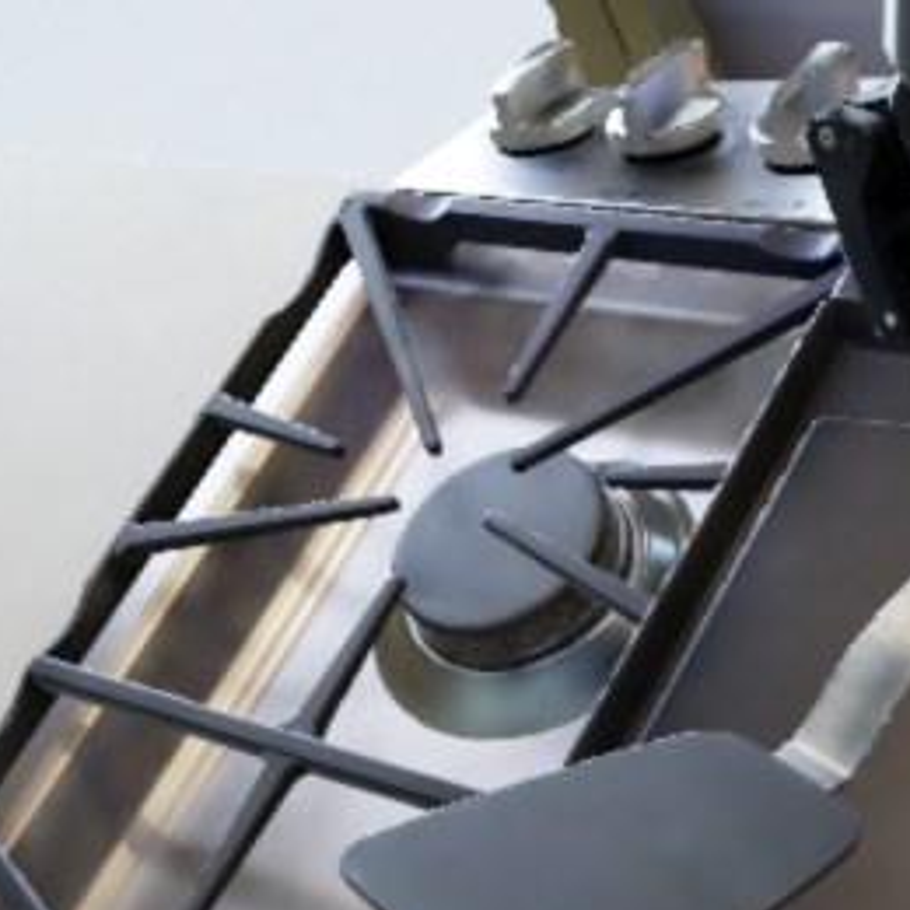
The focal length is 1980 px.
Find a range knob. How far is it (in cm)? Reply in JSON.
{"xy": [670, 82], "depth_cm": 82.6}
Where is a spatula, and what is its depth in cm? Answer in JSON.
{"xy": [708, 859], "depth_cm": 46.6}
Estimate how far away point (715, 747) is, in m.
0.51
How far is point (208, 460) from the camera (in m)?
0.83
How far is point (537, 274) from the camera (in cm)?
83.9
